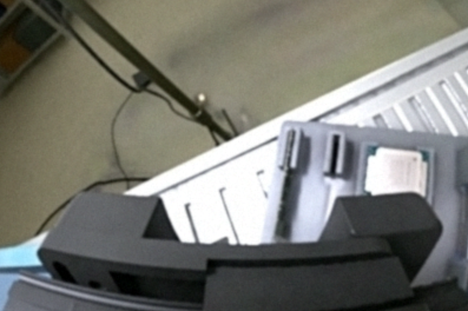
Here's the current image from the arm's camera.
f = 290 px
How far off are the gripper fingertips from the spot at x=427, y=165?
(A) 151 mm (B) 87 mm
A
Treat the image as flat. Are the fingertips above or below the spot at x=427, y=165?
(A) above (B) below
B
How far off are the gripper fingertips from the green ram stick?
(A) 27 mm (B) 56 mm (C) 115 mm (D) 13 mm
B
